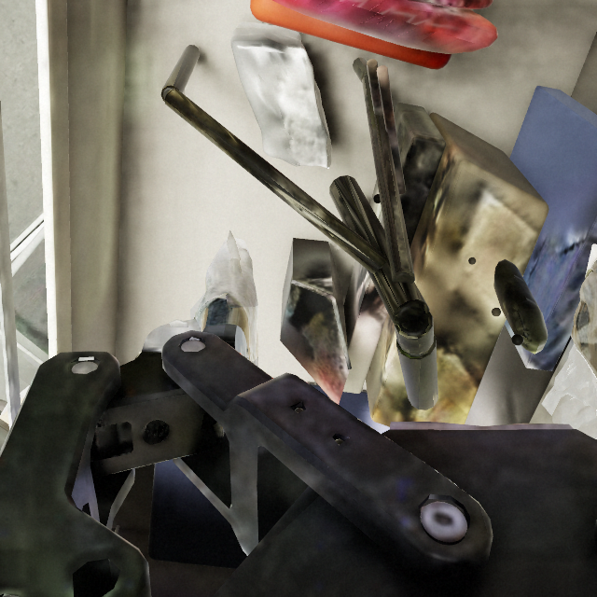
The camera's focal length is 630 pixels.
Q: Looking at this wrist-camera photo, should the end effector go up or down to be pointed right at the small white packet at <277, 78>?
A: up
Q: Looking at this wrist-camera photo, should the end effector go up or down to be pointed right at the dark packet at <308, 300>?
A: down
Q: Looking at this wrist-camera photo, should the end effector go up or down to be pointed right at the point at <465, 50>?
A: up
Q: Looking at this wrist-camera photo, should the end effector go up or down to be pointed right at the point at <385, 3>?
A: up
Q: Looking at this wrist-camera photo, should the end effector go up or down to be pointed right at the point at <447, 43>?
A: up
Q: what's the side-to-side gap from the fingers to the dark packet at <308, 300>
[inches] Just the number. Use signs: + is left.
A: 0.9
Q: Does the small white packet at <277, 78> lie on the left-hand or right-hand side of the gripper?
A: left
Q: Estimate depth: the black tripod stand at <361, 218>. [inches] Just the number.
A: 13.0
